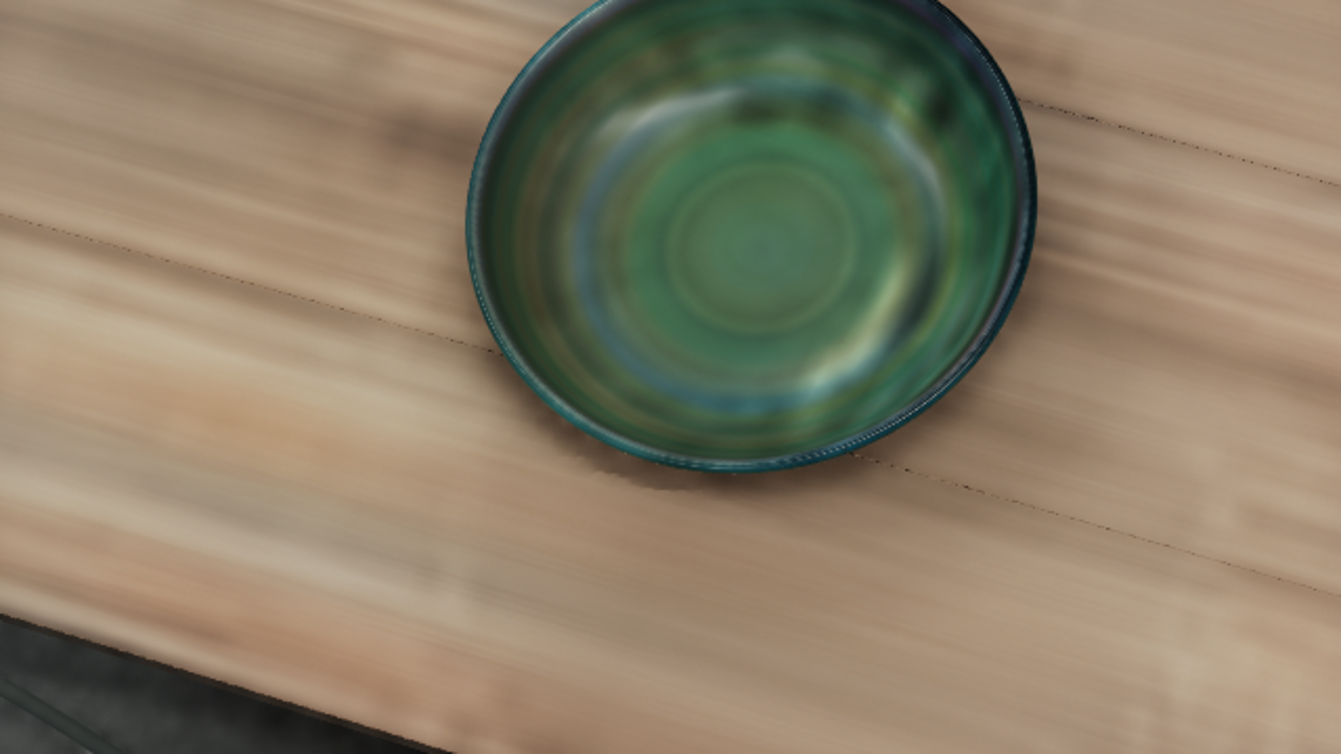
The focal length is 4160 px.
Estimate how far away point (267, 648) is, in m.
1.510
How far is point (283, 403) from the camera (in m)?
1.544
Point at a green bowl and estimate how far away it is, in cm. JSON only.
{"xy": [728, 145], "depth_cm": 154.5}
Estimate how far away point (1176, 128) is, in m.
1.532
